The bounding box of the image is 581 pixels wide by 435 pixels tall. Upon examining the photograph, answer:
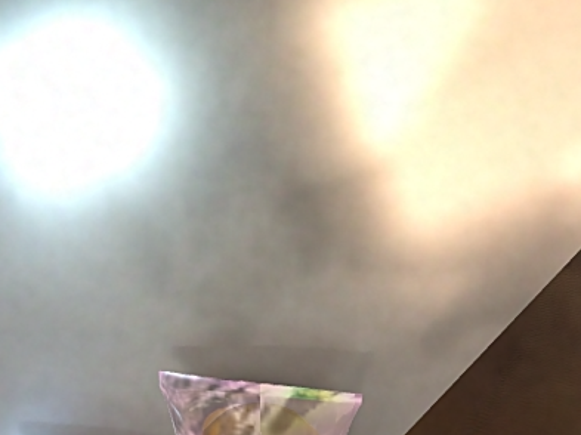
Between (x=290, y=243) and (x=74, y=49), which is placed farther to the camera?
(x=290, y=243)

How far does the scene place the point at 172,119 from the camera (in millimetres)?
162

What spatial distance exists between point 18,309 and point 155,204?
0.073 m

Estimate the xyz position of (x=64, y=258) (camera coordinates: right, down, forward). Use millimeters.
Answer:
(-79, 14, 190)

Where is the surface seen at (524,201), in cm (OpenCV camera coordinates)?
(7.4, -0.6, 18.7)

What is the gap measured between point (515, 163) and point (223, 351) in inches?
4.92

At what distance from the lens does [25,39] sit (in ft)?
0.478

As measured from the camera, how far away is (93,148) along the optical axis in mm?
166

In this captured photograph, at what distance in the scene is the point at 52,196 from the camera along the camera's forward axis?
175 millimetres

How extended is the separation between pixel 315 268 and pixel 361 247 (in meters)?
0.018

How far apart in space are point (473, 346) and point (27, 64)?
18.7 centimetres

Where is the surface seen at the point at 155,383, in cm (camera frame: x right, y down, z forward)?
(-5.6, 6.8, 23.0)

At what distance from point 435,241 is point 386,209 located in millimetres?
22

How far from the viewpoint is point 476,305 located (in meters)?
0.213

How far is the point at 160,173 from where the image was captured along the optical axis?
17.3 centimetres

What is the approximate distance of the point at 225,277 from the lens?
0.199 metres

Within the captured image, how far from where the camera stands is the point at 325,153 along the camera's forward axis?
6.78 inches

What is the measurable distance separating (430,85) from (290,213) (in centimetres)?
5.9

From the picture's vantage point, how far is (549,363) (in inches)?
28.64
